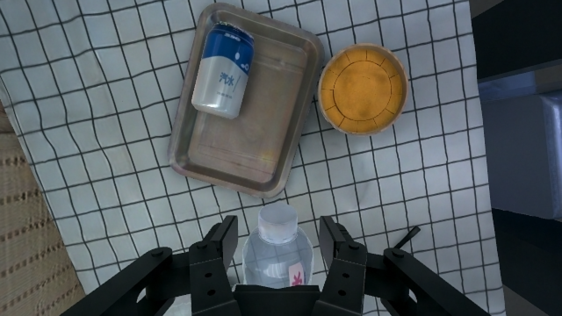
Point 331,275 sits 0.077 meters from the camera.
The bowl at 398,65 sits 0.277 meters from the camera.
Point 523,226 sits 0.517 meters from the camera.
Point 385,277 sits 0.096 meters from the camera.
